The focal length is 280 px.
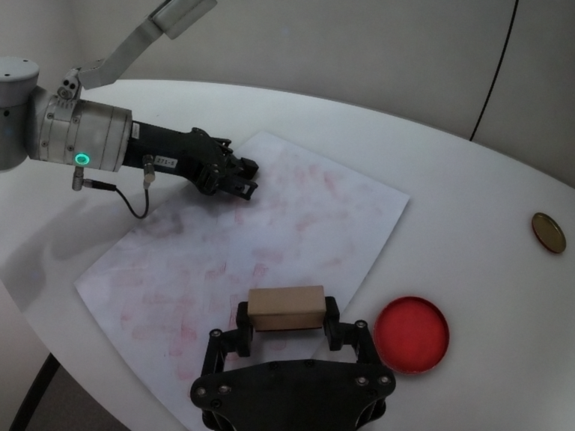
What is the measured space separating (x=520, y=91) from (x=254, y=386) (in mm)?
485

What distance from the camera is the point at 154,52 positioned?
49.8 centimetres

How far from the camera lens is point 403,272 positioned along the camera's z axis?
227 mm

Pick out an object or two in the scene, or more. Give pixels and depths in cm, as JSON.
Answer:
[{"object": "gold round lid", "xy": [543, 229], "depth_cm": 25.4}, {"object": "tan rectangular block", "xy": [303, 307], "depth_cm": 15.2}]

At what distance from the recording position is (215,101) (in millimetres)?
441

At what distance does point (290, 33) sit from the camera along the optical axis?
0.38 metres

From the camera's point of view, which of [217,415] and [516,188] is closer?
[217,415]

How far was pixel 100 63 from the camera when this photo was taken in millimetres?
152

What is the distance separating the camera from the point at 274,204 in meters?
0.28

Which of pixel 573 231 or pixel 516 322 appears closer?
pixel 516 322

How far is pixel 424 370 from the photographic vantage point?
16.0 centimetres

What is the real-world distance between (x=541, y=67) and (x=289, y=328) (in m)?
0.47

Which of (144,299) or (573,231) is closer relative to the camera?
(144,299)

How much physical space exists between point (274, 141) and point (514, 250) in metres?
0.32

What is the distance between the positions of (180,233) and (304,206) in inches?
4.90

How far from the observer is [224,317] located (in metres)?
0.20

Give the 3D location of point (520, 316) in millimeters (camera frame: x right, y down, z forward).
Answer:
(225, 97, 187)

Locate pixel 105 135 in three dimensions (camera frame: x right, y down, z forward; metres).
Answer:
(-0.140, -0.062, 0.176)
